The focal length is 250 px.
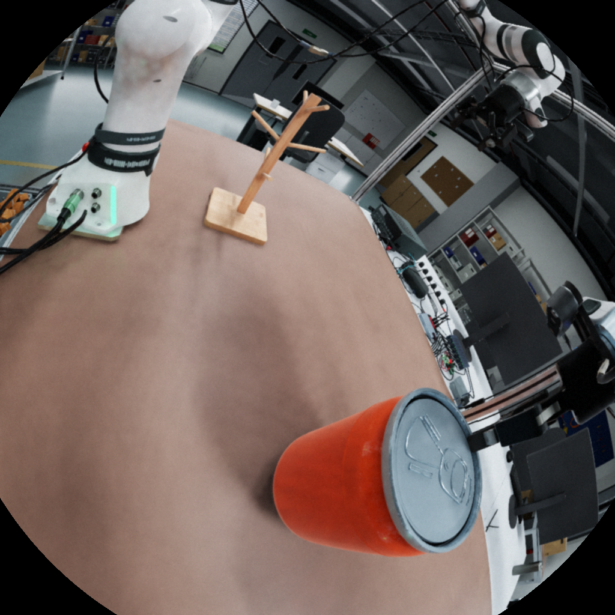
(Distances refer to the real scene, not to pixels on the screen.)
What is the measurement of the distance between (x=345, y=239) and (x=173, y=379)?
29.77 inches

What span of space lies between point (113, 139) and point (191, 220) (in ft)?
0.867

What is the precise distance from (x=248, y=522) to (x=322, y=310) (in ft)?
1.493

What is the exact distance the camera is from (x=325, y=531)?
16.9 cm

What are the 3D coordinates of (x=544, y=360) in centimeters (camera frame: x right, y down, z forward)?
(110.1, 24.7, 76.7)

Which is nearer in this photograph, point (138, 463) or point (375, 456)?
point (375, 456)

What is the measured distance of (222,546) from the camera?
0.654 ft

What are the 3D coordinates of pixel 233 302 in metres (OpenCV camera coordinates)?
(-0.134, -0.008, 0.437)

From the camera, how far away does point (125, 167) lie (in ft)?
0.882

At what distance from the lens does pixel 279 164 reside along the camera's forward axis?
961 mm

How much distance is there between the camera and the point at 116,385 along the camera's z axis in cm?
24.4

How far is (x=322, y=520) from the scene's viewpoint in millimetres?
171

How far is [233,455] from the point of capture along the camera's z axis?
0.952 feet

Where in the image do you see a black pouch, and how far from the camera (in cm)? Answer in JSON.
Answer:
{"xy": [420, 286], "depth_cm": 100.6}

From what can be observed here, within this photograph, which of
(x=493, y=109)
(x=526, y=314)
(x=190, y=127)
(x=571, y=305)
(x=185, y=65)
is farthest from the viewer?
(x=526, y=314)

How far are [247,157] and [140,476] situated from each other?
1004mm

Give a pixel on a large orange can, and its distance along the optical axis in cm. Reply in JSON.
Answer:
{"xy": [333, 490], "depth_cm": 17.0}

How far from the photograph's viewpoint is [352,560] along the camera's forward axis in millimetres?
262

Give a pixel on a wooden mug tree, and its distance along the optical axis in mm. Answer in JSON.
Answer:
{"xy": [248, 226], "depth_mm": 558}

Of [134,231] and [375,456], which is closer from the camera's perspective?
[375,456]
